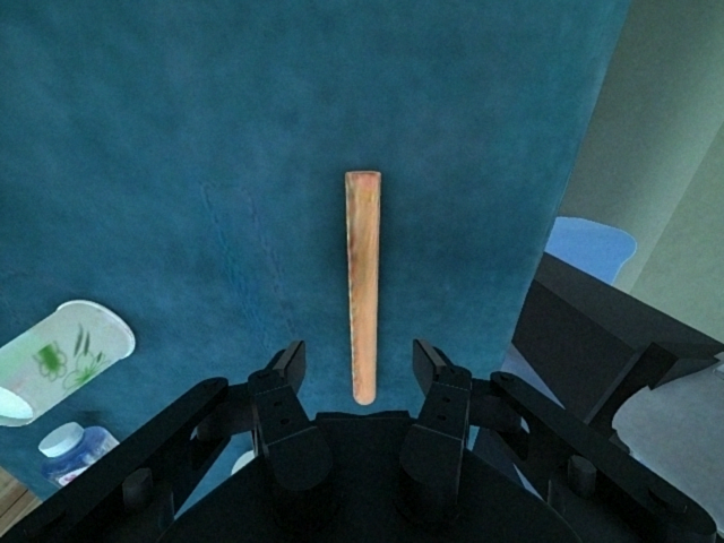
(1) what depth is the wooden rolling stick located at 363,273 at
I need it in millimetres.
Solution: 198 millimetres, roughly.
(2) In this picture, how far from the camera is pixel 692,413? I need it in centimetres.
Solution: 24 centimetres from the camera.
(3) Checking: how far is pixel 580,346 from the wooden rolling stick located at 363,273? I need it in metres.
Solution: Estimated: 0.36 metres.
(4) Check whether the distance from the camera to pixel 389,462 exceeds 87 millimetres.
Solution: No
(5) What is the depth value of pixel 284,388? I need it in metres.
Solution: Approximately 0.08 metres.
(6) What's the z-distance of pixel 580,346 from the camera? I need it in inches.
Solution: Somewhere near 13 inches.
